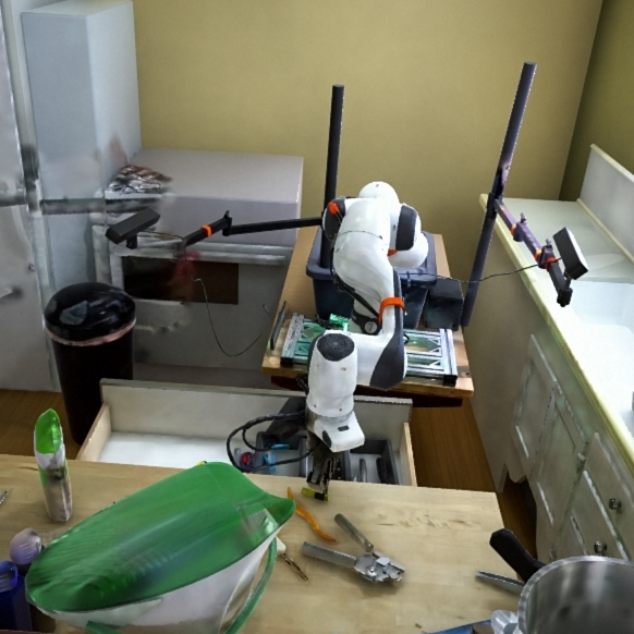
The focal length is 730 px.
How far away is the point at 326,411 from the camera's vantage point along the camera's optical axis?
4.279ft

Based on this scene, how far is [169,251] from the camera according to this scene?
2898 millimetres

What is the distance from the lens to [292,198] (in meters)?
2.876

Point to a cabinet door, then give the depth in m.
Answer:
(534, 409), 2.448 m

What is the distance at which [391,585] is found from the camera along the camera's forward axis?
4.176 feet

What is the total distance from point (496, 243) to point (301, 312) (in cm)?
110.5

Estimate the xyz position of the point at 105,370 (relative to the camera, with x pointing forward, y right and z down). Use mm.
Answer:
(2757, -808, 206)

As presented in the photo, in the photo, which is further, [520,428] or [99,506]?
[520,428]

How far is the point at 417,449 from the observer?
3060mm

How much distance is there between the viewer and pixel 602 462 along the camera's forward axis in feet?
6.051

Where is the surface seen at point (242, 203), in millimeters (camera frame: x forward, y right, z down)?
(2851, -293, -447)

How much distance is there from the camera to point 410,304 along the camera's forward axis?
2.266 m

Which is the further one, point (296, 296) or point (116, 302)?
point (116, 302)

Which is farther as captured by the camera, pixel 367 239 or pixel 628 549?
pixel 628 549

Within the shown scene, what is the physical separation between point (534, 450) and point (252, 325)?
4.172 ft

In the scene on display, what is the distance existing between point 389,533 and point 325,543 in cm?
12.8

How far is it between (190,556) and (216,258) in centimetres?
199.8

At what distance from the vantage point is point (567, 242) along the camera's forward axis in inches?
58.06
